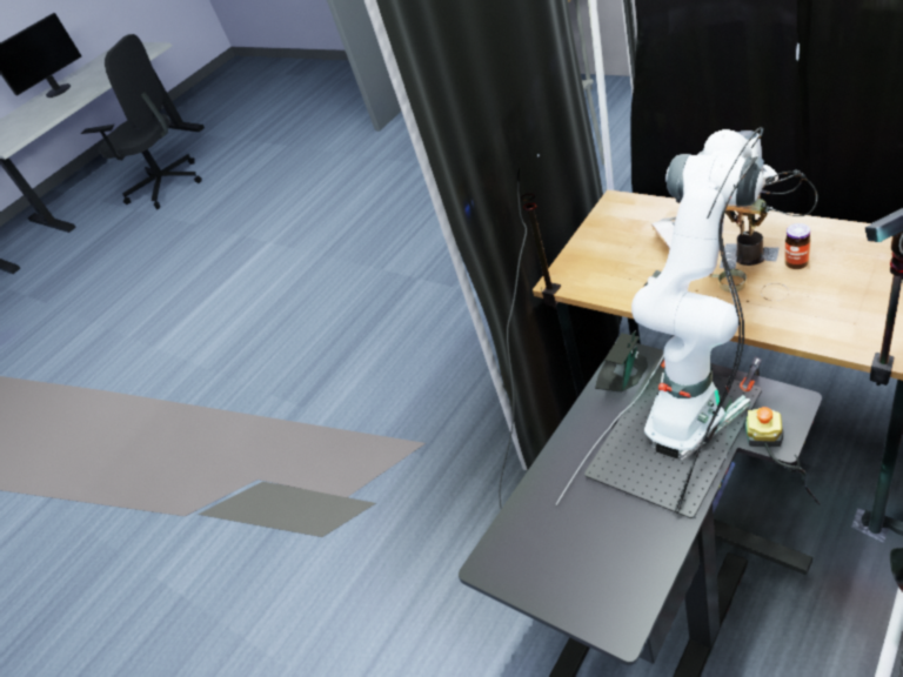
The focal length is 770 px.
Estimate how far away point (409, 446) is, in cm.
341.7
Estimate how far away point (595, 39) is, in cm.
286.2
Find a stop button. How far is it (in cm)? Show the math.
Position in the image: (763, 424)
Opposite edges: (745, 426), (781, 426)
Size in pixels = 781 - 745 = 36 px
Physical size ~ 8.7 cm
Depth = focal length * physical size / size in pixels = 770 * 8.7 / 36 = 186.1 cm
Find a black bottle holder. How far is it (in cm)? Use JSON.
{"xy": [751, 255], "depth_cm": 242.4}
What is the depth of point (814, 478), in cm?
280.0
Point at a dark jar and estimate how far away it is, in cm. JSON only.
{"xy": [797, 247], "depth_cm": 230.5}
